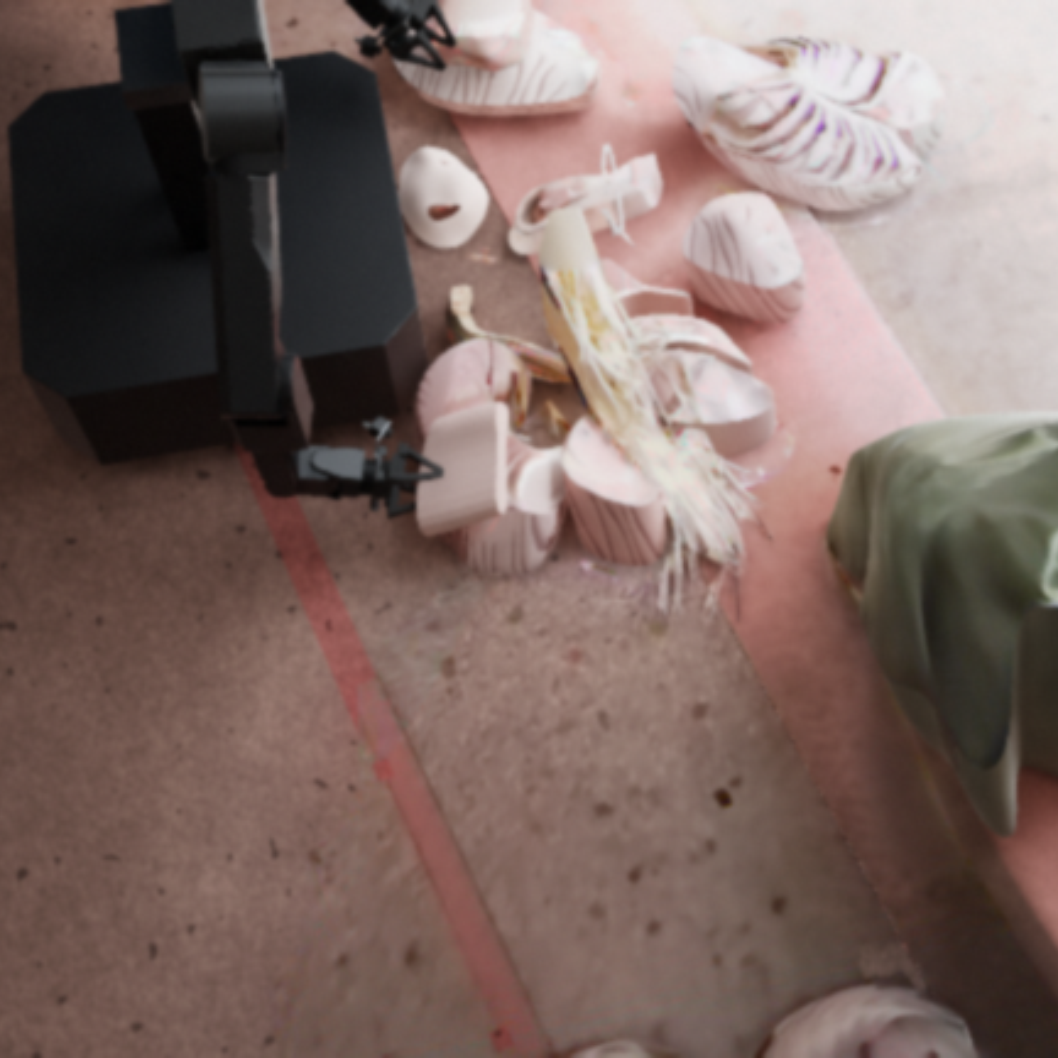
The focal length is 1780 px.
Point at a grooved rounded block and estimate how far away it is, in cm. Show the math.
Position in the image: (765, 287)
Edge pixels: (717, 198), (766, 322)
Size in the image = sqrt((766 - 717)^2 + (322 - 198)^2) = 133 px
Physical size: about 23.0 cm
Distance from the camera = focal length * physical size / size in the image = 1780 * 23.0 / 133 = 307.8 cm
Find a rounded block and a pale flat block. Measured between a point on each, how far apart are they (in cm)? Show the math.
Rounded block: at (637, 522), depth: about 280.5 cm
Pale flat block: at (481, 476), depth: about 273.4 cm
Offset in the image plane: about 24.9 cm
Depth offset = 280.5 - 273.4 = 7.1 cm
Distance = sqrt(offset in the image plane^2 + depth offset^2) = sqrt(24.9^2 + 7.1^2) = 25.9 cm
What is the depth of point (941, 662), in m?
2.44
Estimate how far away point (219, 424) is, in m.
2.84
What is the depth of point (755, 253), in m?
2.94
